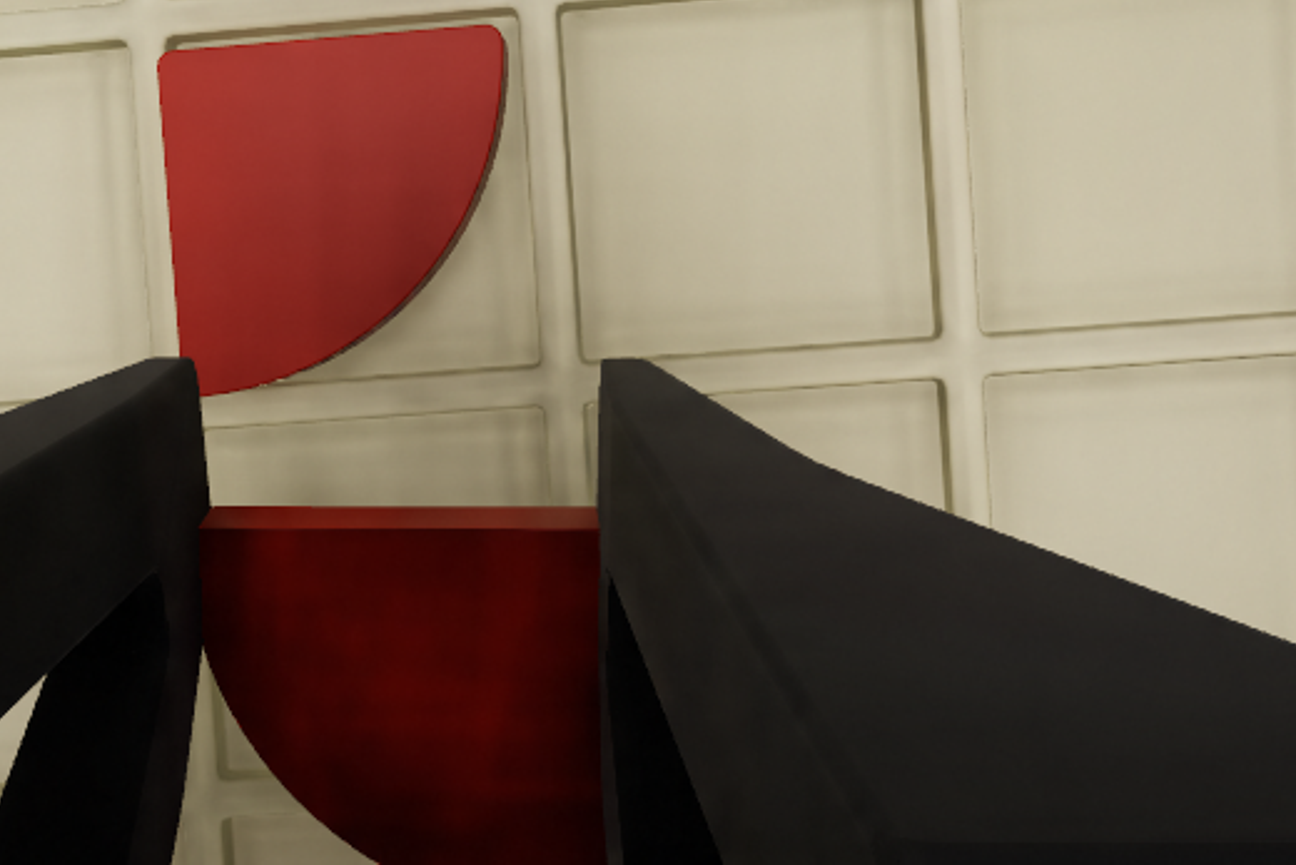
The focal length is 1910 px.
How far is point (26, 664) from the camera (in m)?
0.079
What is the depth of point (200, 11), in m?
0.142
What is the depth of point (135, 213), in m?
0.146
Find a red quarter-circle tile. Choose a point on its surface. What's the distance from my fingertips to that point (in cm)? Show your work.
Where the fingertips would meet: pixel (402, 453), depth ≈ 11.6 cm
Red quarter-circle tile: pixel (335, 230), depth ≈ 14.0 cm
Ahead = object depth - fingertip depth = 14.0 - 11.6 = 2.4 cm
Right of the fingertips ≈ -0.7 cm
Down from the fingertips ≈ -1.5 cm
Total distance = sqrt(ahead^2 + right^2 + down^2) = sqrt(2.4^2 + (-0.7)^2 + (-1.5)^2) = 2.9 cm
